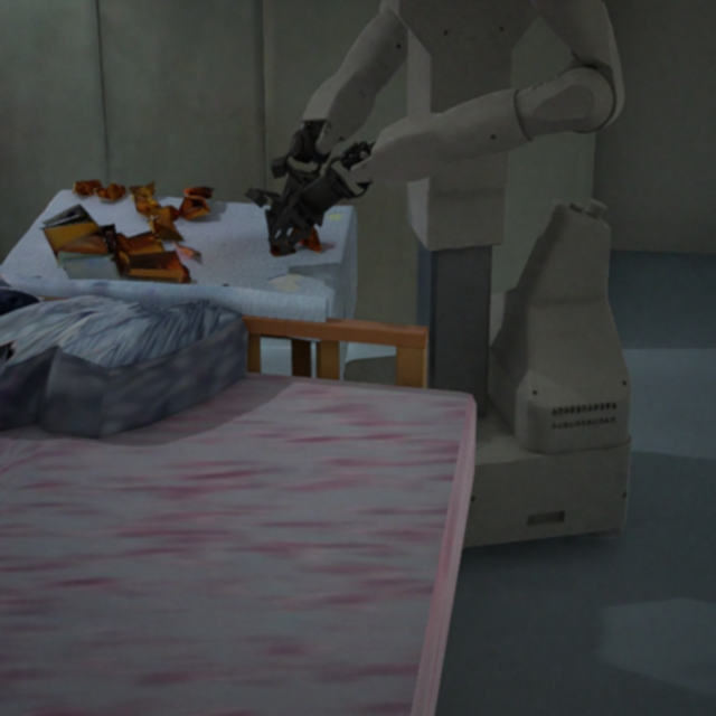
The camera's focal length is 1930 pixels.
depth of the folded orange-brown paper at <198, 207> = 4.09 metres.
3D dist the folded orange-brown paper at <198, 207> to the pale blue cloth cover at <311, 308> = 0.71 metres.
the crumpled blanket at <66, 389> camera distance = 3.29 metres.
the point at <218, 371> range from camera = 3.43 metres.
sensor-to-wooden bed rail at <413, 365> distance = 3.45 metres.
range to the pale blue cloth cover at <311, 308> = 3.47 metres.
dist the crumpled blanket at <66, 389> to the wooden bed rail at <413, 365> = 0.62 metres.
